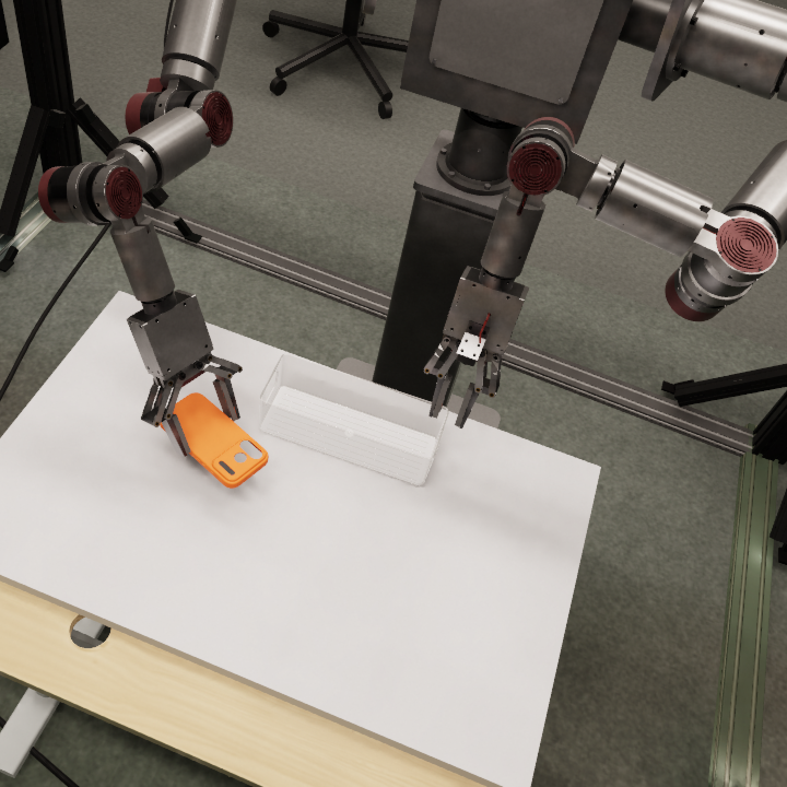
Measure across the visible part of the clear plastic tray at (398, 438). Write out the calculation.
Actual size ≈ 11.9 cm
Edges: (337, 457), (363, 379)
Size in pixels = √((363 - 337)² + (457 - 379)²) = 82 px
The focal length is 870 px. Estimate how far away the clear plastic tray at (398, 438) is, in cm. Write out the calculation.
Distance from the camera = focal length × actual size / size in pixels = 870 × 11.9 / 82 = 126.3 cm
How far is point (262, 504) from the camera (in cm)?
119.1
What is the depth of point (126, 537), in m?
1.14
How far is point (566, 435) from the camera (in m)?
2.18
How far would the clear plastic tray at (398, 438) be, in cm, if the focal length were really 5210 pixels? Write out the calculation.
Distance from the camera = focal length × actual size / size in pixels = 5210 × 11.9 / 82 = 756.1 cm
